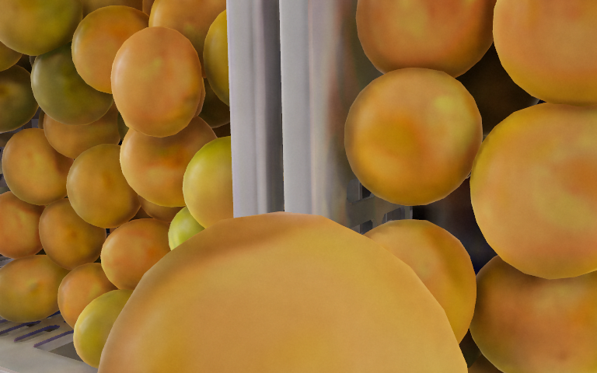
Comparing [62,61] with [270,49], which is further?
[62,61]

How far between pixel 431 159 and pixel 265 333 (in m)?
0.165

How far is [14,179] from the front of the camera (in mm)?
442

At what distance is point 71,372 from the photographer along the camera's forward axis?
0.375m

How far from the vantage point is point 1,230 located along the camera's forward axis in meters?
0.465

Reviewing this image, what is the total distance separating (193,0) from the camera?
12.79 inches

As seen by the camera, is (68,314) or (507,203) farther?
(68,314)

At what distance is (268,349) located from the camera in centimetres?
7.1

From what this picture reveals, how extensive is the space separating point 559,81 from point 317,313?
160 mm

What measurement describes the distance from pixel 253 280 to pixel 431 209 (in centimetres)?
25.9

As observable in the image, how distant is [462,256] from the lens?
0.230m

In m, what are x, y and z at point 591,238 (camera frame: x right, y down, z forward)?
(0.100, 0.018, 0.196)

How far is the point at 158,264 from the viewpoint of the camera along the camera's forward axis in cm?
9.4

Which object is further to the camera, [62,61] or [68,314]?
[68,314]

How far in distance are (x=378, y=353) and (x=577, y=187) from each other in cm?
14.9

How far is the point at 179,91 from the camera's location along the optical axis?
0.302 m

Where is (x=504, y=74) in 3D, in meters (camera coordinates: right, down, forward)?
(0.092, -0.050, 0.256)
